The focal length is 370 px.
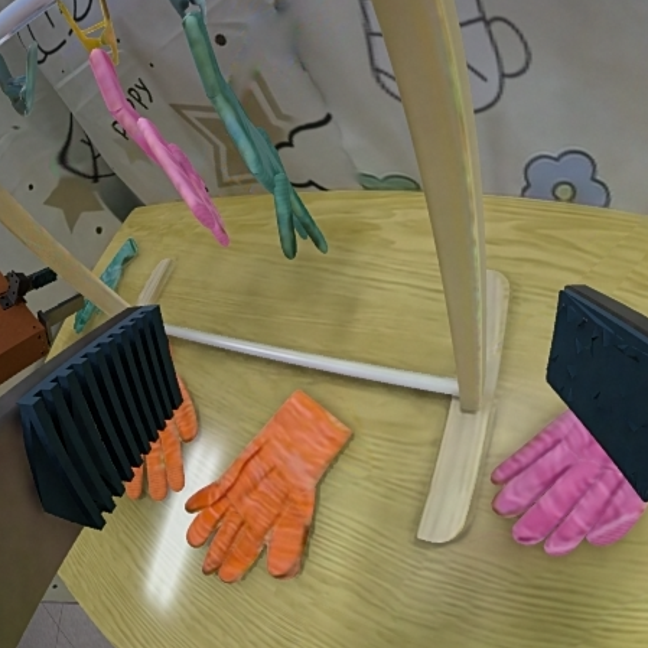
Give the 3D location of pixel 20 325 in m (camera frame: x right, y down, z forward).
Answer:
(-0.369, 0.003, 0.345)

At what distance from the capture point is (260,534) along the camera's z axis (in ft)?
0.838

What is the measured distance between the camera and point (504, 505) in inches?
7.88

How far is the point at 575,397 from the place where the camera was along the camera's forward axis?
0.198 ft

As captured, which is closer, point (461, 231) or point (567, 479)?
point (461, 231)

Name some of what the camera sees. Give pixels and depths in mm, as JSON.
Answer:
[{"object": "pink glove", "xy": [145, 129], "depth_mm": 172}, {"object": "white plastic hanger", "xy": [15, 91], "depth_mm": 151}, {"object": "orange glove", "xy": [305, 446], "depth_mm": 275}, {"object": "teal glove", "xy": [230, 113], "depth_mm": 181}]

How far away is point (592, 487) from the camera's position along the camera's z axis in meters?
0.181

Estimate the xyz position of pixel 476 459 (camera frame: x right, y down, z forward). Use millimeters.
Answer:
(102, 92, 223)

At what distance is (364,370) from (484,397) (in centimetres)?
9.1

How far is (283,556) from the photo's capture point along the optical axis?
23.9 cm

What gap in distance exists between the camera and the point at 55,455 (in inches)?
1.57

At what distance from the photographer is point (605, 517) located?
16.6 cm

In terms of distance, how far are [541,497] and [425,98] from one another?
0.239 meters

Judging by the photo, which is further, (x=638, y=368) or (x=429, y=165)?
(x=429, y=165)

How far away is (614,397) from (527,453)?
0.198 m

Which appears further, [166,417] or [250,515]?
[250,515]

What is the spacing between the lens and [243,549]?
25.5 cm

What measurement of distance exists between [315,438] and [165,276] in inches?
13.21
